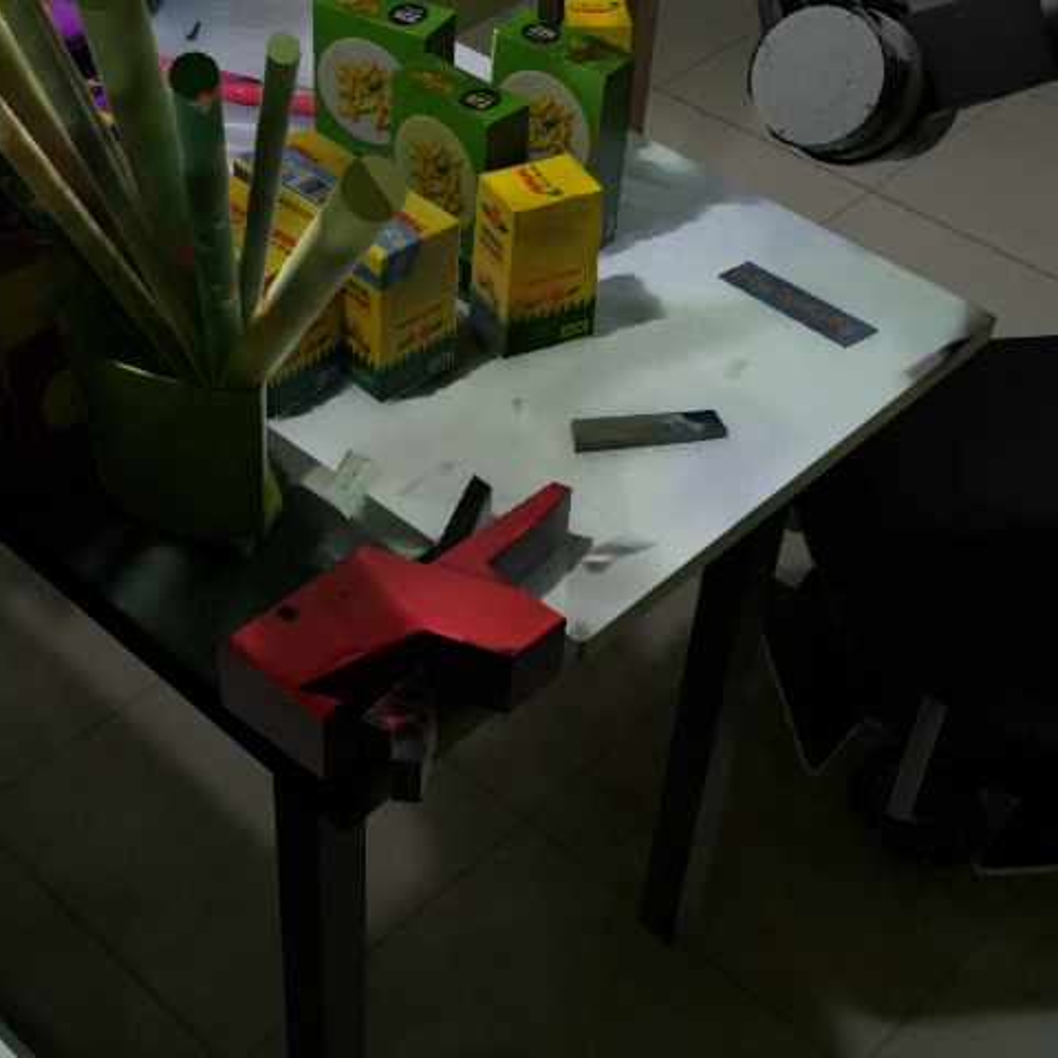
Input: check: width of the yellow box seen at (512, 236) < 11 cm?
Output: yes
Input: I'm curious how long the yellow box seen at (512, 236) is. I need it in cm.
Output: roughly 13 cm
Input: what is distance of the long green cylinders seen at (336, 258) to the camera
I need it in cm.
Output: roughly 74 cm
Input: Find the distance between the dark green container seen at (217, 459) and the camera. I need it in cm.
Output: roughly 104 cm
